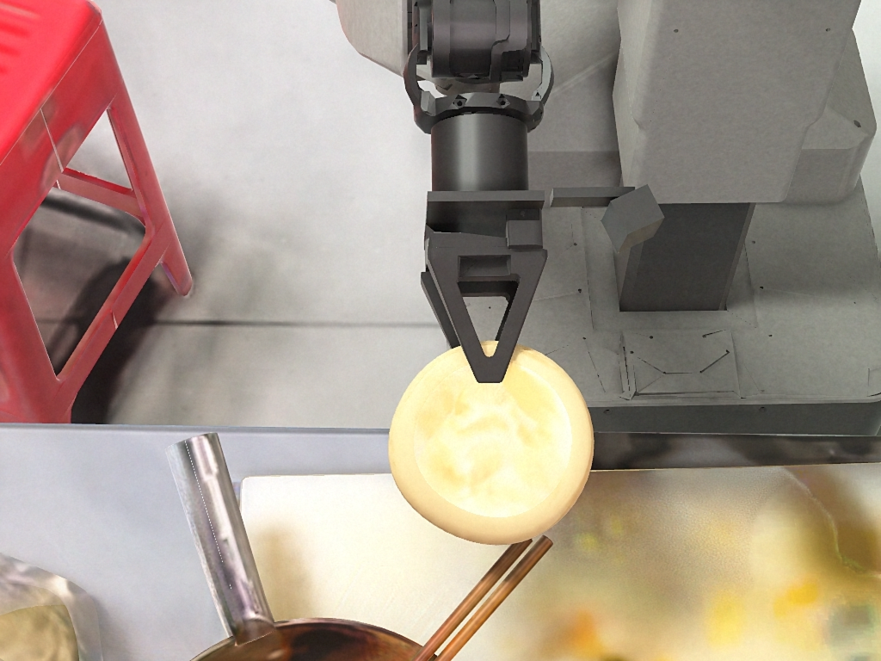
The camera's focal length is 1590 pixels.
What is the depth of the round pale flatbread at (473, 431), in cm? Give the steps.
True size ~ 11.4 cm
Edge pixels: (402, 396), (583, 487)
Size in pixels = sqrt((583 - 402)**2 + (487 - 396)**2) = 203 px
Distance from the camera = focal length * true size / size in pixels = 1590 * 11.4 / 203 = 89.3 cm
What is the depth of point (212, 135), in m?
2.246
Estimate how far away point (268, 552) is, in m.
1.026
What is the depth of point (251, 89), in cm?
229.6
